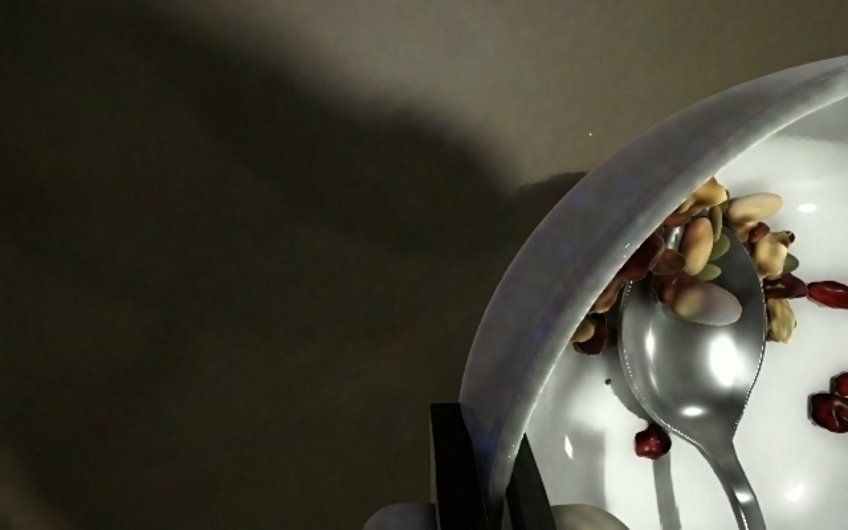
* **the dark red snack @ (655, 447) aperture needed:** 1.2 centimetres
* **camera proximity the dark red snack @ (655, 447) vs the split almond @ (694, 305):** The split almond
